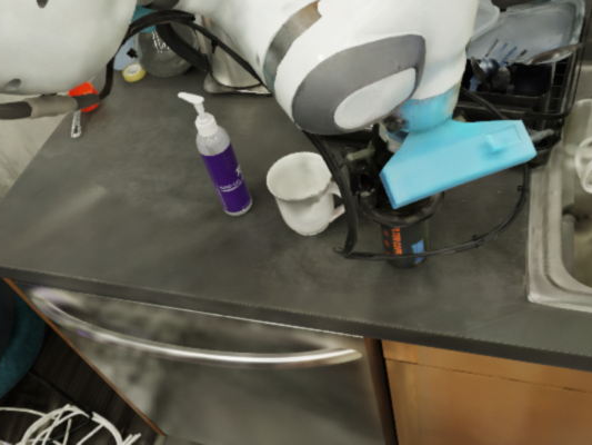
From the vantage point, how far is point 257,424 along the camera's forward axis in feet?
3.910

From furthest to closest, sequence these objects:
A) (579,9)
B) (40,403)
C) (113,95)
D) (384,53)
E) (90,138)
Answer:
(40,403)
(113,95)
(90,138)
(579,9)
(384,53)

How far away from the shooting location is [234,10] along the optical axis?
46.1 cm

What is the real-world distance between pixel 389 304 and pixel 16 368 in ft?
3.563

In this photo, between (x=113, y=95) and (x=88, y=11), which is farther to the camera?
(x=113, y=95)

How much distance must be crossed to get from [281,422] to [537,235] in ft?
2.052

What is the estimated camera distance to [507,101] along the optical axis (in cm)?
75.0

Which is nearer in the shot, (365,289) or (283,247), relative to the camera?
(365,289)

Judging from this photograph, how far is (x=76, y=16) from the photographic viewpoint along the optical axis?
268 mm

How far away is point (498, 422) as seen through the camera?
3.061ft

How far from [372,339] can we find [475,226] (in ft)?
0.712

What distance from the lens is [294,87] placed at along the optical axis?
41.8 centimetres

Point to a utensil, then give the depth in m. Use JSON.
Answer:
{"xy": [561, 50], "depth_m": 0.698}

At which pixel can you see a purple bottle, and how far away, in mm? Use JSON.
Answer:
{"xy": [222, 158], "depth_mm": 813}

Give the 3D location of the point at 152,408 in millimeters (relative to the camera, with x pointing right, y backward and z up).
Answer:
(-326, -1322, -423)

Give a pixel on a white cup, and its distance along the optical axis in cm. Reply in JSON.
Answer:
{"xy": [291, 190], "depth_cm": 86.3}

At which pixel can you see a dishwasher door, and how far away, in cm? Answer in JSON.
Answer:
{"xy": [272, 382], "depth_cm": 98.1}

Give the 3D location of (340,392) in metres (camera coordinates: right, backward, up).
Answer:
(0.072, -0.937, -0.273)

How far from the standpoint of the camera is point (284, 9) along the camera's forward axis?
1.401 ft

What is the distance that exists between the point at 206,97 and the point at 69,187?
11.99 inches

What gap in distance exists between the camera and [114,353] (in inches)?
42.81
